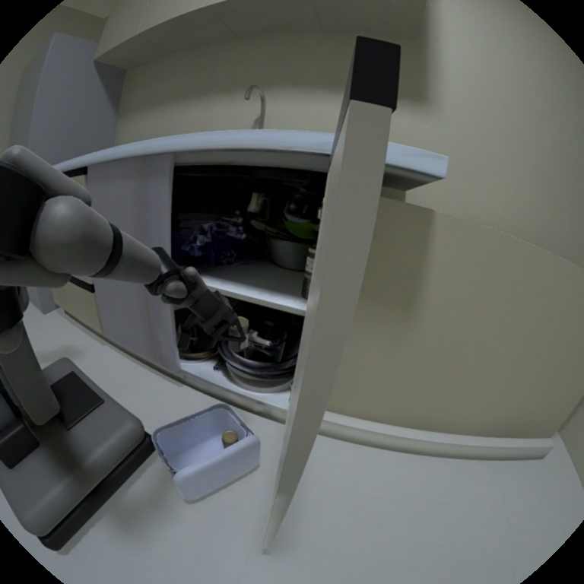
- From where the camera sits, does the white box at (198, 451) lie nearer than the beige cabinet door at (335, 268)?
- Nope
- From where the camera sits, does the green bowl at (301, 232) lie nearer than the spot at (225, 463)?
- Nope
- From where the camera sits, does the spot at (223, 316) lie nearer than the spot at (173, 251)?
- Yep
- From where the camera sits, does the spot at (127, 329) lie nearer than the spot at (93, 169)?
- Nope
